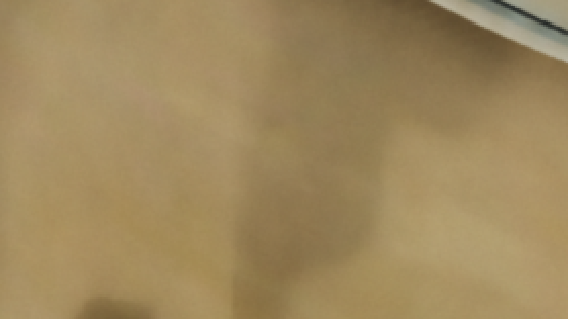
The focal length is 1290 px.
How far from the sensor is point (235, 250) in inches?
7.68

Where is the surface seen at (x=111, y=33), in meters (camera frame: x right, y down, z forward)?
(-0.026, -0.019, 0.191)

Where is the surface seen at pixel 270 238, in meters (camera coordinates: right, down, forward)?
(-0.002, 0.012, 0.196)

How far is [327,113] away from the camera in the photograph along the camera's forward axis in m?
0.195

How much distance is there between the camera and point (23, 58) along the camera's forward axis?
19.0 cm

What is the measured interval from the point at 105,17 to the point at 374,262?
55 millimetres

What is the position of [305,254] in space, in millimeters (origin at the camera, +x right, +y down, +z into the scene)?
(3, 14, 196)

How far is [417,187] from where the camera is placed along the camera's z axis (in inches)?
7.79

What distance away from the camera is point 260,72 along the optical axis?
0.194m

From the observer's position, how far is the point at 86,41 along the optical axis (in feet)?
0.625

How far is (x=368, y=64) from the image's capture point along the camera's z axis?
7.70 inches

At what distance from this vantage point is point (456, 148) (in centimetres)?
19.8

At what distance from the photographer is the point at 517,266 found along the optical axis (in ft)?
0.657
